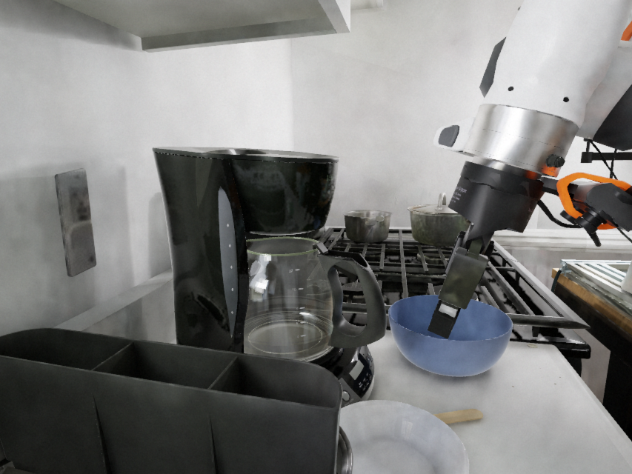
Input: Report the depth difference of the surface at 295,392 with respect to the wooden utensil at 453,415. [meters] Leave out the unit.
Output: -0.16
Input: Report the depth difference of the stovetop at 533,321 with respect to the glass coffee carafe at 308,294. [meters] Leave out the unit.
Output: 0.20
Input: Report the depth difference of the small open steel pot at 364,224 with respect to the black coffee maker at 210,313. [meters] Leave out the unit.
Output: 0.67
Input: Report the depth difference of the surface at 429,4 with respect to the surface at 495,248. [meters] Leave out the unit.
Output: 0.21
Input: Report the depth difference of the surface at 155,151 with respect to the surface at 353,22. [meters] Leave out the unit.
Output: -0.94
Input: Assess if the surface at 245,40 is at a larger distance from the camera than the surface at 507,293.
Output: No
